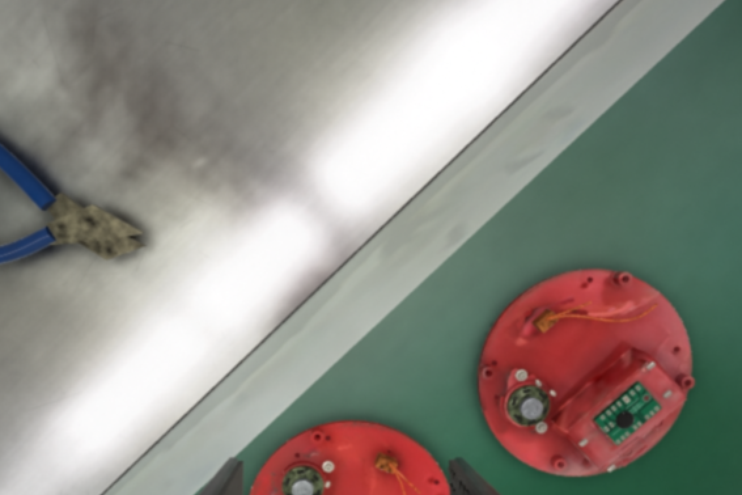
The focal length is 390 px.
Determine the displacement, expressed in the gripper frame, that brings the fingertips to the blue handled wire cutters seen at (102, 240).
12.9 cm to the left, 11.0 cm up, 4.2 cm forward
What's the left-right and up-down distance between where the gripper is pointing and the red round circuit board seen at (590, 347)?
14.6 cm to the right, 5.1 cm up
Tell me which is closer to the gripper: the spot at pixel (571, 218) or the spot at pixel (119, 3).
the spot at pixel (571, 218)
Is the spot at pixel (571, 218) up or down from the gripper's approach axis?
up
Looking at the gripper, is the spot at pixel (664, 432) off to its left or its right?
right
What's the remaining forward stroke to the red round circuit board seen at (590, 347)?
6.6 cm
